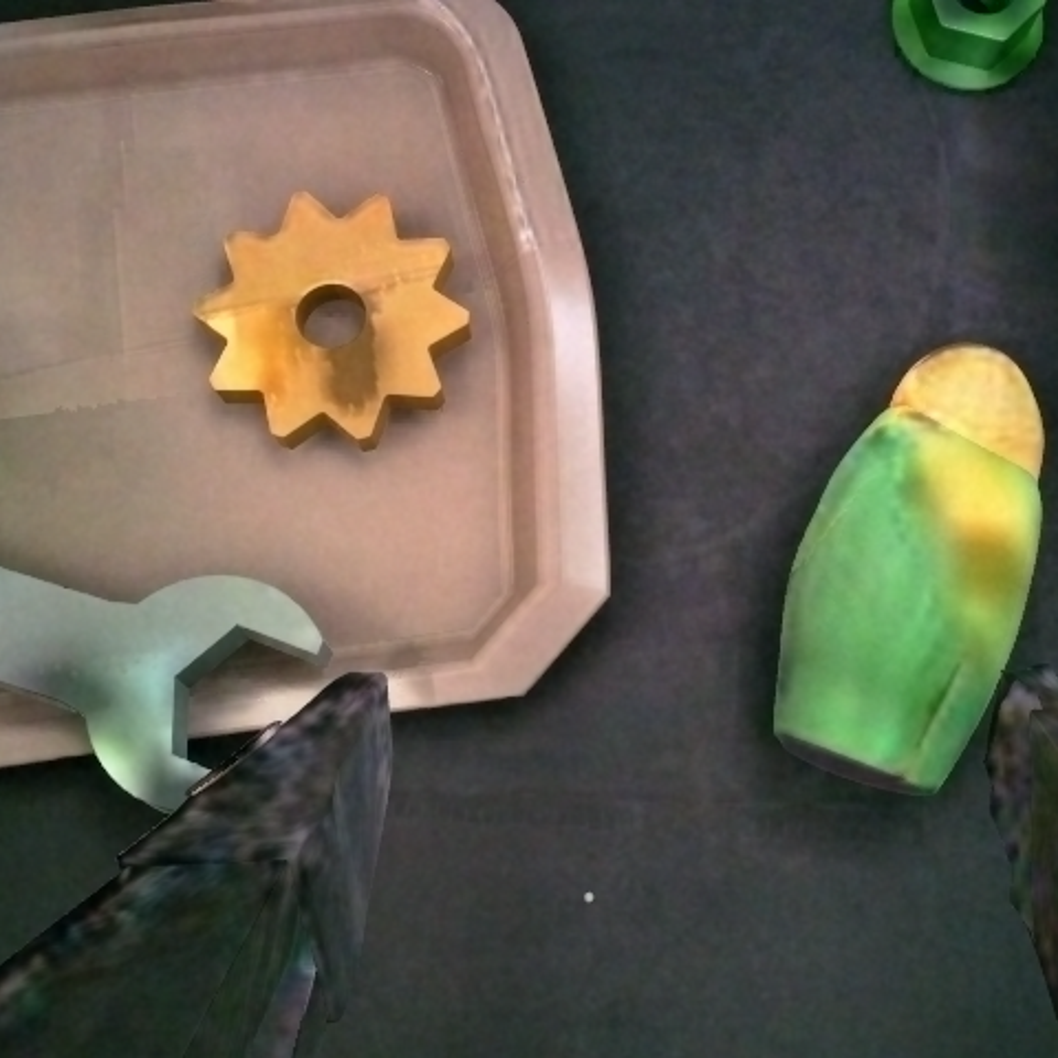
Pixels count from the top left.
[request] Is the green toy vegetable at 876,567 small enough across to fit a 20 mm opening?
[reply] No
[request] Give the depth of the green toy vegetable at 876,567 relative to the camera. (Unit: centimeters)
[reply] Roughly 23.6 cm from the viewpoint.
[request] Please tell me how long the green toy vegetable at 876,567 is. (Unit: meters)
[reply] Maybe 0.083 m.
